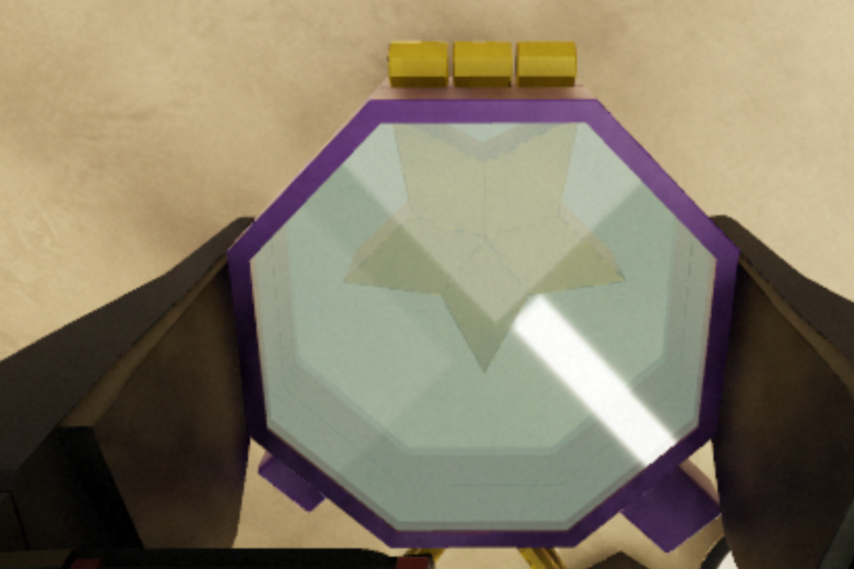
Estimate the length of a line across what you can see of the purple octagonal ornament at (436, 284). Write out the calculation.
Physical size ≈ 8.0 cm
Endpoints: (324, 143), (621, 515)
Apparent size = √((621 − 324)² + (515 − 143)²) = 476 px
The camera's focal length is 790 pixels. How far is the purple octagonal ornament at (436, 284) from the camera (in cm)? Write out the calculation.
Depth = focal length × physical size ÷ apparent size = 790 × 8.0 ÷ 476 = 13.3 cm
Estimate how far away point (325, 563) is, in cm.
6.7
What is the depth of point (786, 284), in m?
0.12
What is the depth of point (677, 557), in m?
0.28
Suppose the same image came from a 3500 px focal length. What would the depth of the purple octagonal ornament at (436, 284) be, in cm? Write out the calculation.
Depth = focal length × physical size ÷ apparent size = 3500 × 8.0 ÷ 476 = 58.8 cm
